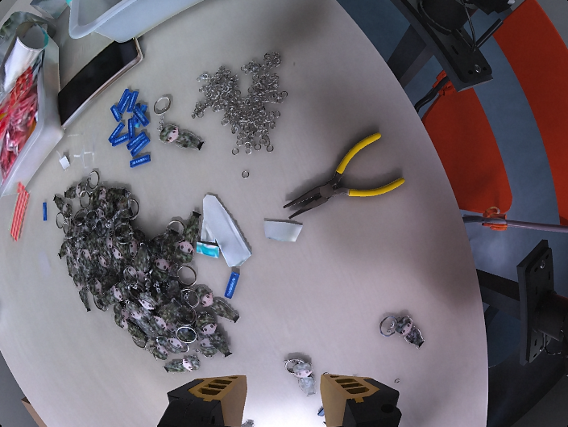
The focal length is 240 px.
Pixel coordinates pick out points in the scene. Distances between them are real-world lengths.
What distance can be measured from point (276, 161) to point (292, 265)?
0.108 meters

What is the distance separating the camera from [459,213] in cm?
23.7

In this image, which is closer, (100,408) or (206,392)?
(206,392)

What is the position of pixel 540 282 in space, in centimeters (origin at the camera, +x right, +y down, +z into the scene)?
(37.1, 10.1, 20.2)

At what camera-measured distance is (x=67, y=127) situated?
10.17 inches

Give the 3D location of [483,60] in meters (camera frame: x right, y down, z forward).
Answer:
(0.269, -0.205, 0.203)

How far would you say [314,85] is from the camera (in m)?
0.243

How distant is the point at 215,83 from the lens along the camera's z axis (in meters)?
0.243

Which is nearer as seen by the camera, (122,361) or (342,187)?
(342,187)

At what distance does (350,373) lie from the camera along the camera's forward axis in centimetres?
24.4

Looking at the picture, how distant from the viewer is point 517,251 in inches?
36.56

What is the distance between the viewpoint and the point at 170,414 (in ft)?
0.209

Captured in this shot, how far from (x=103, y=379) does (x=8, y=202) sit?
40.3cm

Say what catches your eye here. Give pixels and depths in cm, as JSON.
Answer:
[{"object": "white paper scrap", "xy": [288, 228], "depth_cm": 24.4}, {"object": "camouflage keychain", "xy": [304, 383], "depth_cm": 24.3}]

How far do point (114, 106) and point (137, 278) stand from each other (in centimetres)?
22.5

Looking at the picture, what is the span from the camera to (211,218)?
0.247 metres

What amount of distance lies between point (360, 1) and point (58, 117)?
147.7cm

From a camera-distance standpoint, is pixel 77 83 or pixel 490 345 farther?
pixel 490 345
